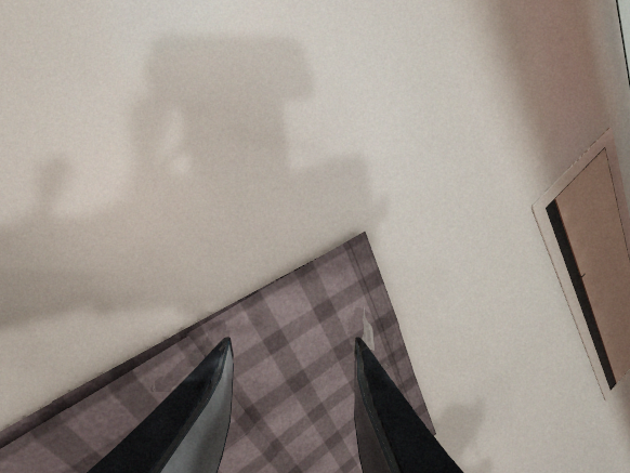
camera-to-point 172,131 distance: 0.170 metres.
the flat pinkish-brown rectangle @ 581,208 camera depth: 0.315 metres.
point 47,159 depth (from camera): 0.155 metres.
